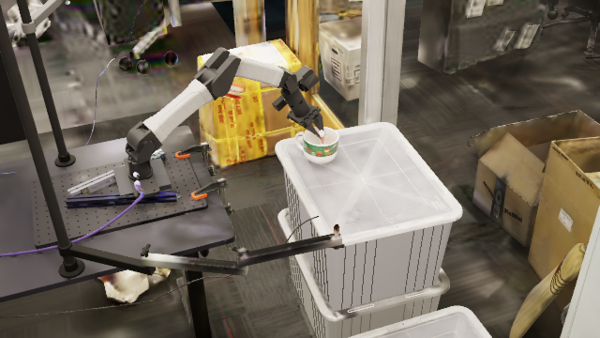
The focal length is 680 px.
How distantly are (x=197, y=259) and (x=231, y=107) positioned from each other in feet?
5.641

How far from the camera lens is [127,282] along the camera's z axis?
267.5 centimetres

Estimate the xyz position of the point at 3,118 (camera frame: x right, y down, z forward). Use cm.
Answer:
(-86.1, -14.6, 197.8)

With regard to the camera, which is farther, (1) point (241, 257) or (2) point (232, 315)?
(2) point (232, 315)

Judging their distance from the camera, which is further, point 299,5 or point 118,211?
point 299,5

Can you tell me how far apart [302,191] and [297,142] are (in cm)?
23.9

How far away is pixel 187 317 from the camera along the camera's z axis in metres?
2.546

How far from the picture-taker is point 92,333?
2.491 m

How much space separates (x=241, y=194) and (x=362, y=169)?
102.7 cm

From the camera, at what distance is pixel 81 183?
6.445 feet

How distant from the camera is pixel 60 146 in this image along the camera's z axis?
80.00 inches

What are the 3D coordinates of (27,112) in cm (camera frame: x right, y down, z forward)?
(-56.7, -11.8, 141.8)

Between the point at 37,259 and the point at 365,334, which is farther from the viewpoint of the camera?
the point at 365,334

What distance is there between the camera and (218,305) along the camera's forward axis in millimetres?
2593

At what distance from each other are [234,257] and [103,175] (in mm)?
972

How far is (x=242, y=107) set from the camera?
10.532 feet

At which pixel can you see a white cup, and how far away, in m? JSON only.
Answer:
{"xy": [312, 145], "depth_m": 2.214}

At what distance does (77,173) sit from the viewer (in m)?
2.007
